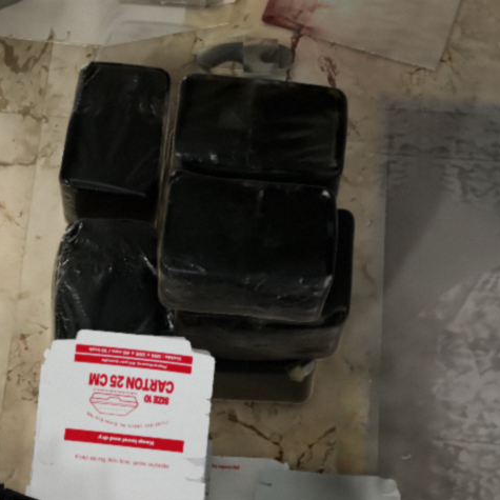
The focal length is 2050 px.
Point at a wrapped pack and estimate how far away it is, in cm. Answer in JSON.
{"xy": [287, 234], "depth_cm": 449.1}
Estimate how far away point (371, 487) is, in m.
4.926
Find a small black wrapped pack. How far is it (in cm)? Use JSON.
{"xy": [108, 138], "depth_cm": 515.9}
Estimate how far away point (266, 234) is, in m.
4.495
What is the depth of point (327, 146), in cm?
461.7
